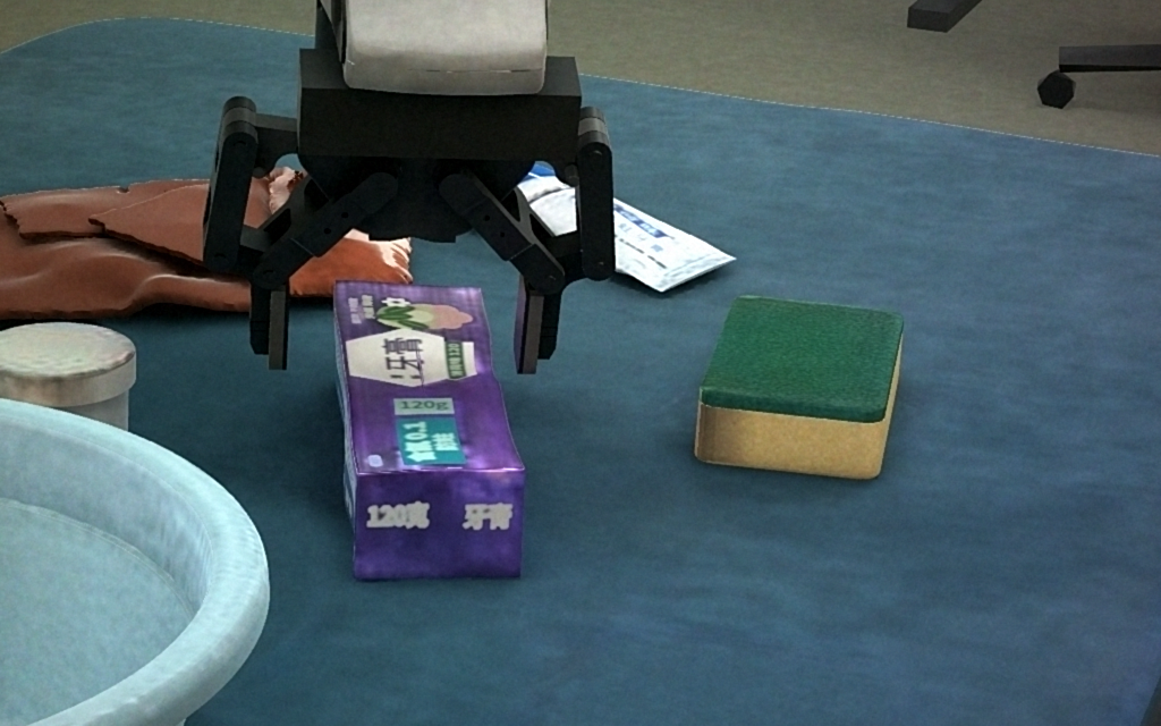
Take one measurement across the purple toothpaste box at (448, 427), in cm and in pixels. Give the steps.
Real size ~ 5.6 cm
Edge pixels: (344, 430), (508, 426)
Size in the image = sqrt((508 - 344)**2 + (430 - 426)**2) = 164 px
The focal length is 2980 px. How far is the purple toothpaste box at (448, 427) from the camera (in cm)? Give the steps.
Distance from the camera = focal length * real size / size in the image = 2980 * 5.6 / 164 = 101.8 cm
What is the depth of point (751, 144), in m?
1.493
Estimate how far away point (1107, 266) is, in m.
1.339
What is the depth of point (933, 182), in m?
1.448
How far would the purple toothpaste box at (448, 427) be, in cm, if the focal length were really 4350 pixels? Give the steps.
Distance from the camera = focal length * real size / size in the image = 4350 * 5.6 / 164 = 148.5 cm
